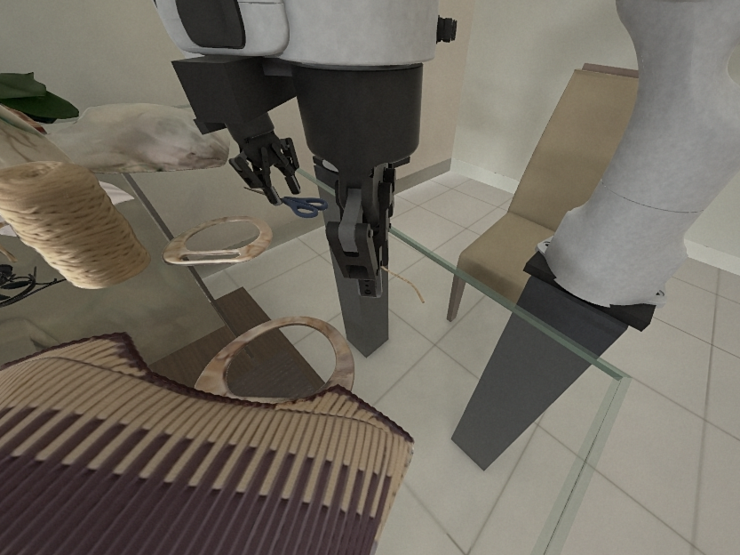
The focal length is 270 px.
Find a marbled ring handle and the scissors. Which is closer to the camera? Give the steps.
Marbled ring handle: at (169, 254), depth ≈ 43.2 cm
Scissors: at (302, 202), depth ≈ 56.0 cm
Compare the depths: 43.2 < 56.0
Answer: marbled ring handle
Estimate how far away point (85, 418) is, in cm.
15.9
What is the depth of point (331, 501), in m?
0.161
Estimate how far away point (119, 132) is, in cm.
62.4
